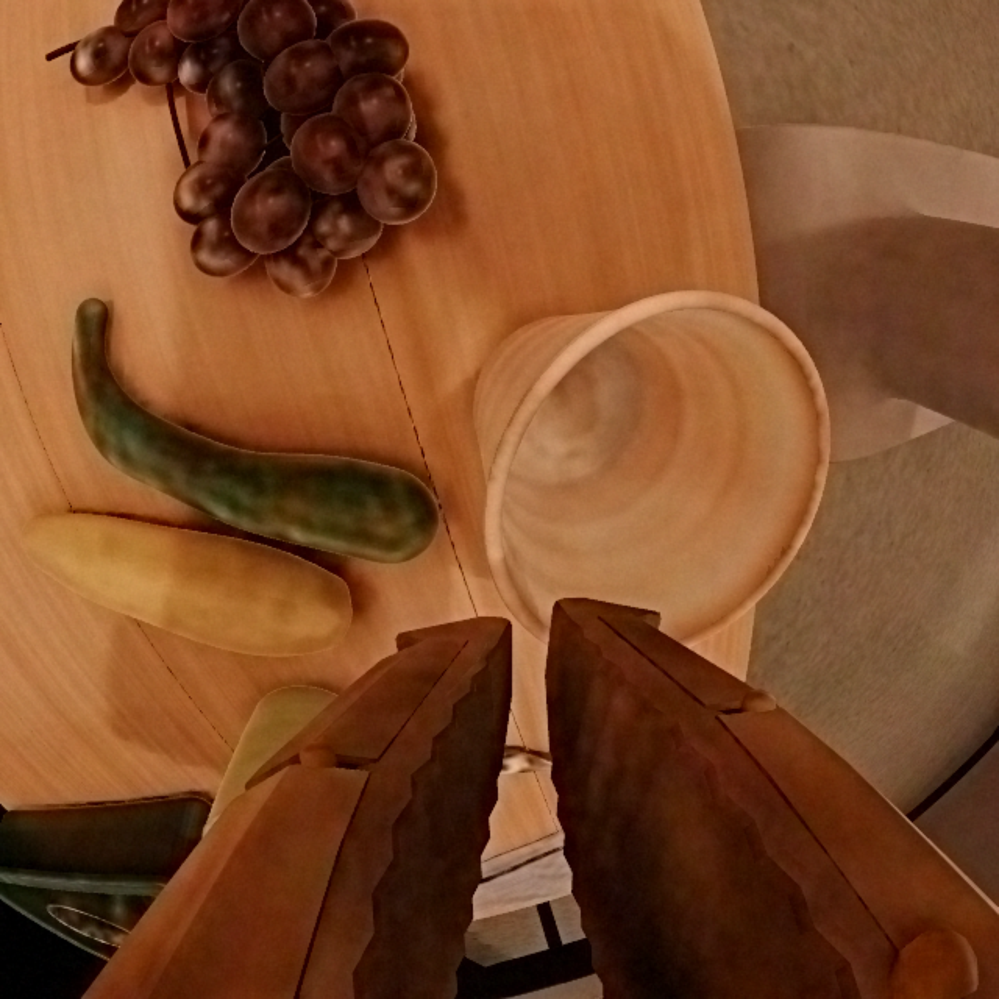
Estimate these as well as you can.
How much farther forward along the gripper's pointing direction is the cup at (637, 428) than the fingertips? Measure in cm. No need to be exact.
12
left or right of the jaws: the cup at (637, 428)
right
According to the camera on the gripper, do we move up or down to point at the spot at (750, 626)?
down
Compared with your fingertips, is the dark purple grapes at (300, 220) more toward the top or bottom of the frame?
top
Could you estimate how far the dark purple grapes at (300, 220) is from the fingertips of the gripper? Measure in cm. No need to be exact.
11
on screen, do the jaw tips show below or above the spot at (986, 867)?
above
